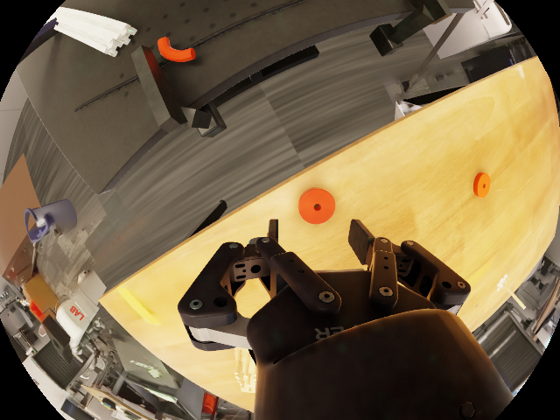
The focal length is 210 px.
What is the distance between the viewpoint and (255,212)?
0.210m

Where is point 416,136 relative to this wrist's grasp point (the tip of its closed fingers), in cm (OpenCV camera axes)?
(12.1, -9.5, 1.0)

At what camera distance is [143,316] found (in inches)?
10.65

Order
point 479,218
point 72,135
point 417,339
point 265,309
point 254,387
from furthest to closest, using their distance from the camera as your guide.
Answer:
point 254,387, point 479,218, point 72,135, point 265,309, point 417,339

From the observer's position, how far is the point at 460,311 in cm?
27.9

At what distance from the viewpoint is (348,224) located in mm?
214

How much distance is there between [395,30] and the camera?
15.1cm

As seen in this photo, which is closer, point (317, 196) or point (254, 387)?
point (317, 196)

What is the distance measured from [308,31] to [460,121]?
0.688 feet

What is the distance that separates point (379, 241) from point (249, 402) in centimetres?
57.5

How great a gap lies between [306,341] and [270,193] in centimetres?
15.8

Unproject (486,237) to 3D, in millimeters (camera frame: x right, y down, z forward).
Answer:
(352, 47, 223)

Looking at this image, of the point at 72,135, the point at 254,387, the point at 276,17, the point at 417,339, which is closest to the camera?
the point at 417,339

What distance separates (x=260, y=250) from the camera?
0.113m

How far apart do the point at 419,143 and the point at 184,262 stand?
309mm

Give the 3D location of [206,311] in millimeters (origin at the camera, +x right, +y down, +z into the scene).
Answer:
(-27, 37, 67)

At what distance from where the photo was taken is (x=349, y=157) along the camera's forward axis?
7.55 inches

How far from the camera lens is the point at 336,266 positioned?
23.1 cm

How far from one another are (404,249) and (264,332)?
3.95 inches

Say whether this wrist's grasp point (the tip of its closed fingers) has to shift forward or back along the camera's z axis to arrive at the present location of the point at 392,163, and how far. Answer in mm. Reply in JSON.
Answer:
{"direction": "forward", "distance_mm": 21}

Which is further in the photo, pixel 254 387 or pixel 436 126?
pixel 254 387

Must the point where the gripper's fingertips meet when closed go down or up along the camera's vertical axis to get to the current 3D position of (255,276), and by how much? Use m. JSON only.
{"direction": "down", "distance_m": 0.025}

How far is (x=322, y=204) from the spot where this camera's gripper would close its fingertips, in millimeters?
34

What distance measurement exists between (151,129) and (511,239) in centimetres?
61.8

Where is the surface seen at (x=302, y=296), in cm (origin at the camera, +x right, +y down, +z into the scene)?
(0.9, 3.3, 7.5)

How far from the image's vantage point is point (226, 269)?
94mm
